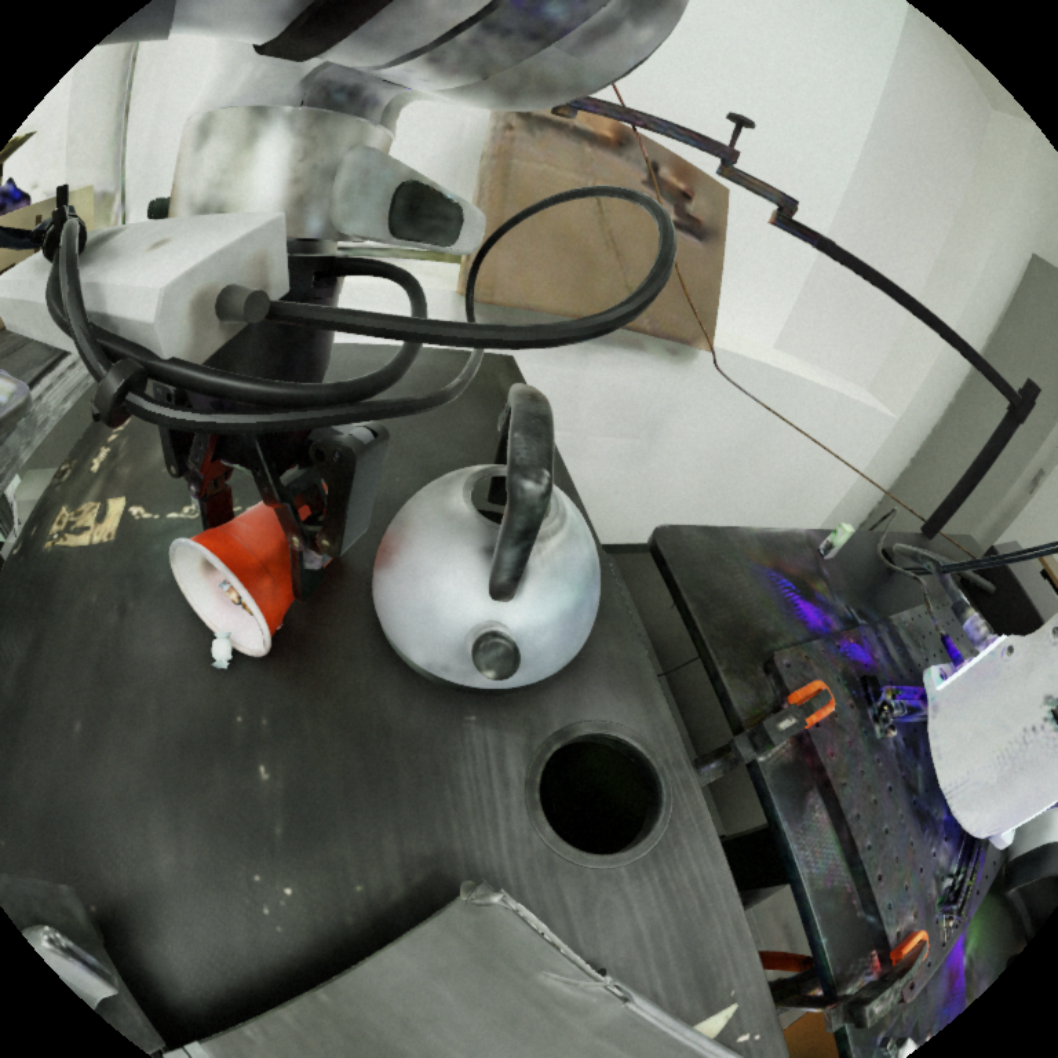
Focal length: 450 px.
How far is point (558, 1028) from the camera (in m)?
0.091
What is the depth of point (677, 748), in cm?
24.1
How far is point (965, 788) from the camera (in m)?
0.165
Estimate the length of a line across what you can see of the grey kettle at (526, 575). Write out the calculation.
Physical size ≈ 11.7 cm
Edges: (426, 484), (589, 632)
Size in the image = √((589 - 426)² + (632 - 484)²) = 220 px
